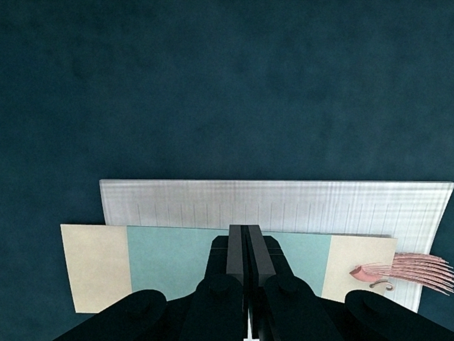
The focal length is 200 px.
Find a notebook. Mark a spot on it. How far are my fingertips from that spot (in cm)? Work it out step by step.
Where the fingertips would meet: pixel (244, 251), depth ≈ 9.0 cm
Notebook: pixel (294, 208), depth ≈ 12.6 cm
Forward = object depth − fingertip depth = 12.6 − 9.0 = 3.6 cm
Right of the fingertips ≈ 3.3 cm
Down from the fingertips ≈ -1.3 cm
Distance = √(forward² + right² + down²) = √(3.6² + 3.3² + (-1.3)²) = 5.1 cm
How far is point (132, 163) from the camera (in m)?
0.12
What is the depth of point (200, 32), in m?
0.10
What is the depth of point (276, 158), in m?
0.12
